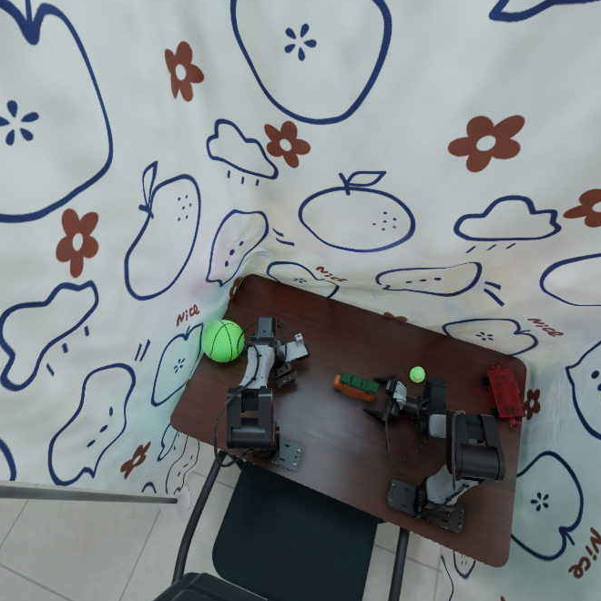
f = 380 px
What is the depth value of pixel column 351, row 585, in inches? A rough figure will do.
I'd estimate 47in.
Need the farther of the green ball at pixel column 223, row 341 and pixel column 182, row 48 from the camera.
The green ball at pixel column 223, row 341 is deeper.
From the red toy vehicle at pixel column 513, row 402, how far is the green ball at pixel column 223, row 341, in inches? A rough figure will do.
My estimate is 35in.
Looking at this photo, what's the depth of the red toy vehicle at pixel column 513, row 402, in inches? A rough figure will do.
46in.
